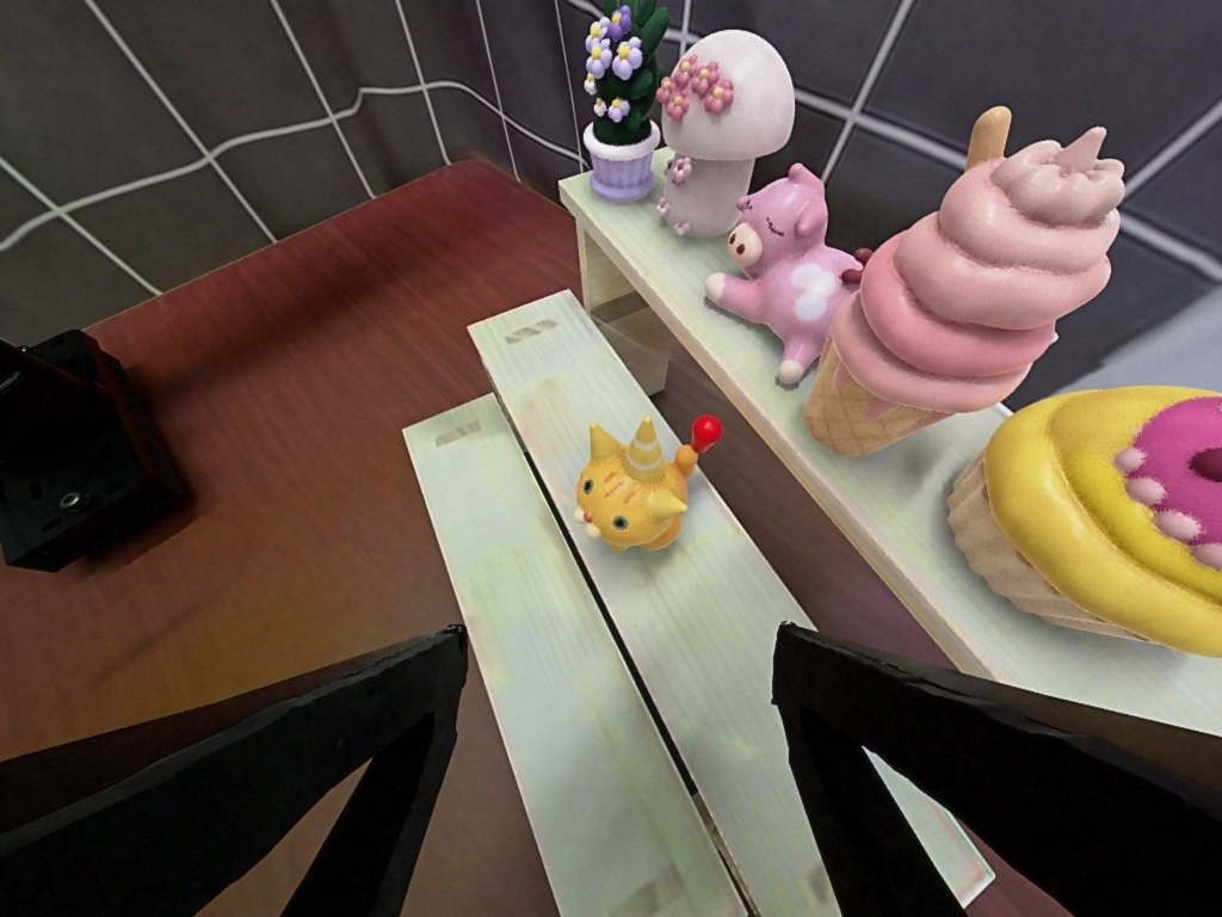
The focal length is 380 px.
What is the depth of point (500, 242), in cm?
43.4
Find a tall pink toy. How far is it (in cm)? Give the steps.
Location: (894, 352)
Endpoints: (896, 235), (1045, 351)
Apparent span = √((1045 − 896)² + (351 − 235)²) = 189 px
Real span ≈ 3.4 cm
Depth = focal length × real span ÷ apparent span = 380 × 3.4 ÷ 189 = 6.8 cm
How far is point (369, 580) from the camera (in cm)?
26.1
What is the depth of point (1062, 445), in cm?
7.6
